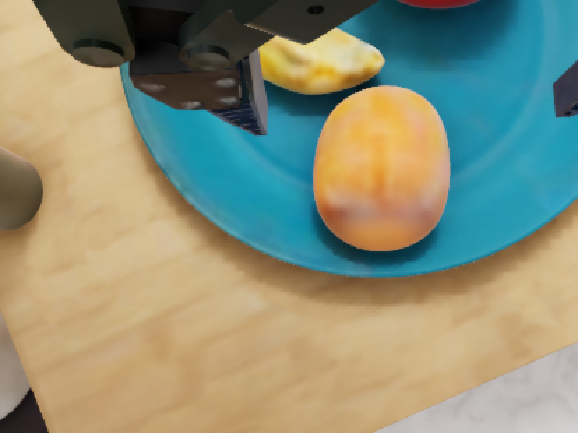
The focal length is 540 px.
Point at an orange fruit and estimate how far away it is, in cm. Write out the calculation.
Location: (355, 166)
Endpoints: (381, 86), (381, 251)
Span in the image = 251 - 86 = 165 px
True span ≈ 7.1 cm
Depth = focal length * true span / span in the image = 540 * 7.1 / 165 = 23.2 cm
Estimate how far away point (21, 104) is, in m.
0.29
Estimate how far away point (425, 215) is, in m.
0.23
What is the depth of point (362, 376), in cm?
26.6
